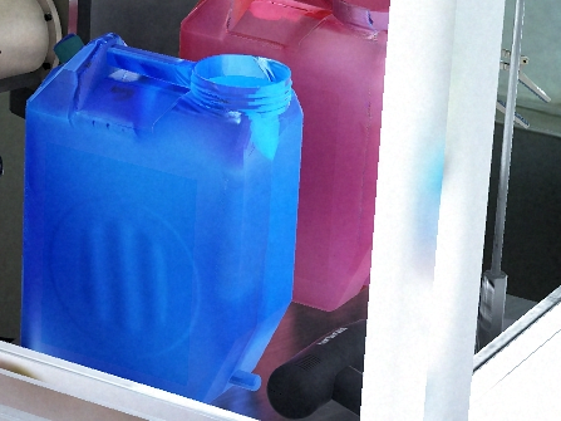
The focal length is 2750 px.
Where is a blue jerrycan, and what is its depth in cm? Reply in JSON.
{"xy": [146, 260], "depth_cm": 327.3}
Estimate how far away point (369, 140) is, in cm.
349.2
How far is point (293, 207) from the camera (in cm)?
331.2
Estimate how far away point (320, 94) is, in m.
3.51
